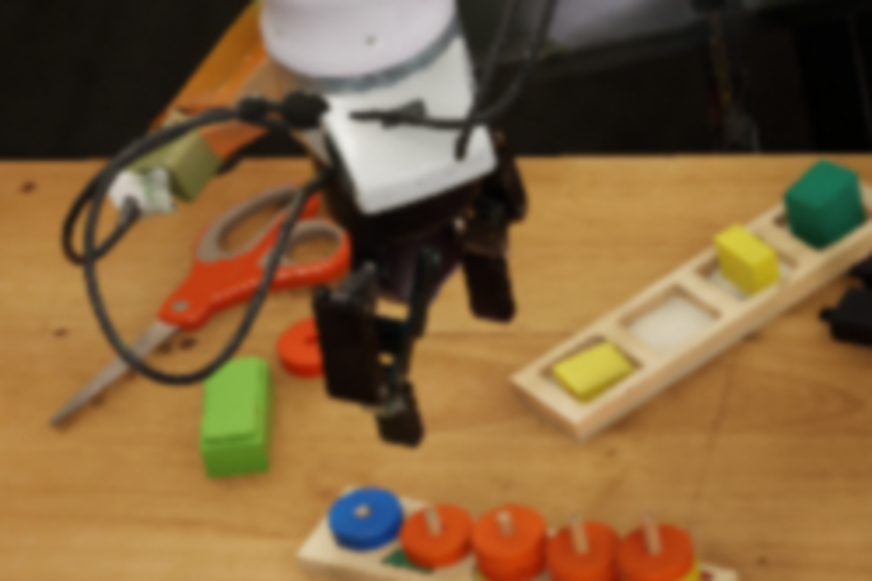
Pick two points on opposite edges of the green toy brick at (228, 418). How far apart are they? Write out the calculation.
True size ≈ 3.4 cm
Edges: (203, 418), (273, 418)
Size in pixels = 273 − 203 = 70 px
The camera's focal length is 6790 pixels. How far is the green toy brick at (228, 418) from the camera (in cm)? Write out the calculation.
Depth = focal length × true size ÷ size in pixels = 6790 × 3.4 ÷ 70 = 329.8 cm
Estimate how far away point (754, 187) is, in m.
3.439
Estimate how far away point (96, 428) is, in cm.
339.5
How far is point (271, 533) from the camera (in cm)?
330.6
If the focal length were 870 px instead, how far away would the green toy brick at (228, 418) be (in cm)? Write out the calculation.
Depth = focal length × true size ÷ size in pixels = 870 × 3.4 ÷ 70 = 42.3 cm
